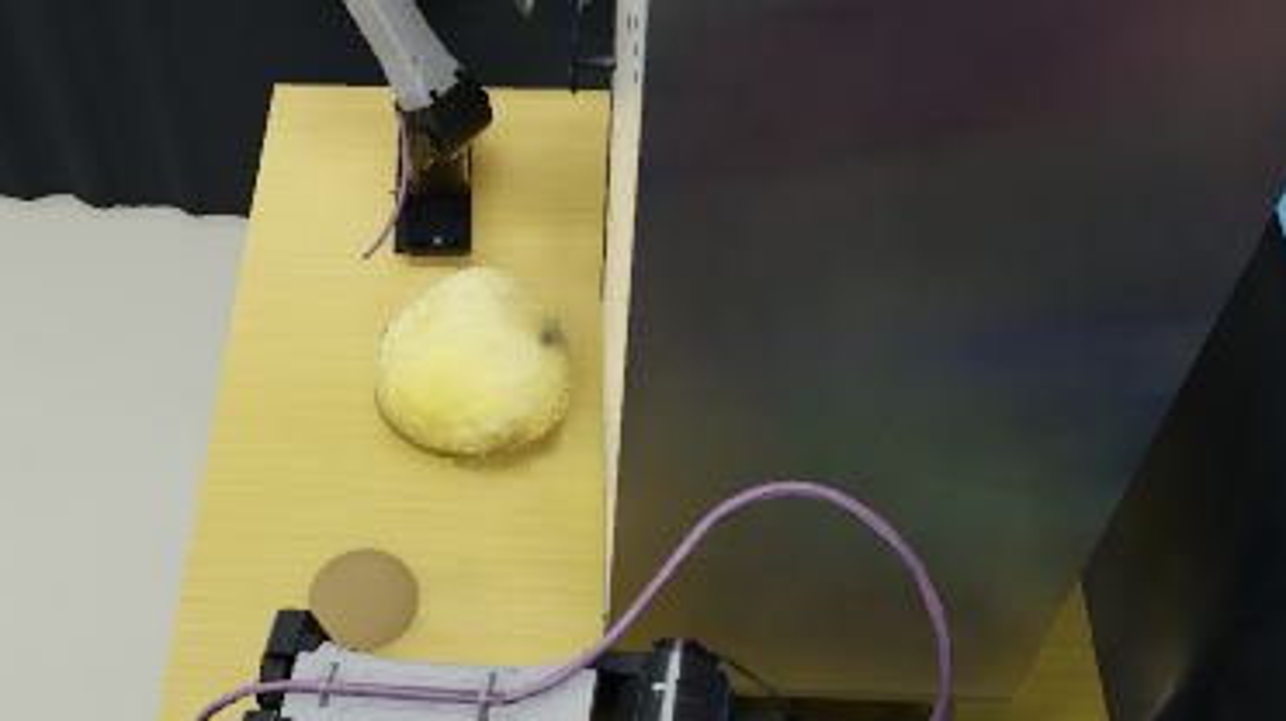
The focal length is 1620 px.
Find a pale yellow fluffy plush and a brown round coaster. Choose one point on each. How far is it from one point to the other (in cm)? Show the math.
Pale yellow fluffy plush: pixel (483, 383), depth ~ 148.7 cm
Brown round coaster: pixel (372, 584), depth ~ 148.7 cm
Offset in the image plane ~ 21.1 cm
Depth offset = 148.7 - 148.7 = 0.0 cm
Straight-line distance = sqrt(offset in the image plane**2 + depth offset**2) = sqrt(21.1**2 + 0.0**2) = 21.1 cm
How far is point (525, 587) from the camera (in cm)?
148.0
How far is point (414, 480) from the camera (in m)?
1.56
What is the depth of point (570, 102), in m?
1.86
